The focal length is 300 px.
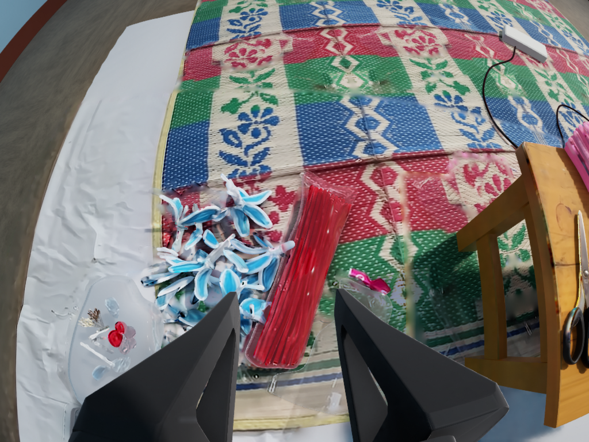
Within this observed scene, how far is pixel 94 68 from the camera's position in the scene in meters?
0.792

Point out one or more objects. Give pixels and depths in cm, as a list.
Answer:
- blue flower (203, 271): 46.6 cm
- scissors (582, 343): 16.8 cm

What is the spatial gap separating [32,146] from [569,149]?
1.270 meters

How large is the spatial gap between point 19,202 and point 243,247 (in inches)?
29.04

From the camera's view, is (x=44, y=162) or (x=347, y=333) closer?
(x=347, y=333)

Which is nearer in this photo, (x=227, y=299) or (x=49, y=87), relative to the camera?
(x=227, y=299)

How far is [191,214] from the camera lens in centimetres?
48.9

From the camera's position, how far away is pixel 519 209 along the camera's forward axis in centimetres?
29.9

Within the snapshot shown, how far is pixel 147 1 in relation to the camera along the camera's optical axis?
3.130 ft

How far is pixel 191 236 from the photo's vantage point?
498 millimetres

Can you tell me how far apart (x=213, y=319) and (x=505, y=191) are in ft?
1.287

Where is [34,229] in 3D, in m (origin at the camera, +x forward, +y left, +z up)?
(0.571, 0.672, -0.022)

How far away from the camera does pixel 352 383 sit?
9.2 centimetres

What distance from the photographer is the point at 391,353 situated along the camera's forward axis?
63 millimetres

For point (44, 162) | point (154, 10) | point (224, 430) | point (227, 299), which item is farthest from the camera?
point (154, 10)

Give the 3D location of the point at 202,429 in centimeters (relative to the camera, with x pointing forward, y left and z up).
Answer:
(8.0, 3.0, -6.9)

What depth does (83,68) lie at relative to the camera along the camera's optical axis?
80.6cm

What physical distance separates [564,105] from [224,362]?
1037 mm
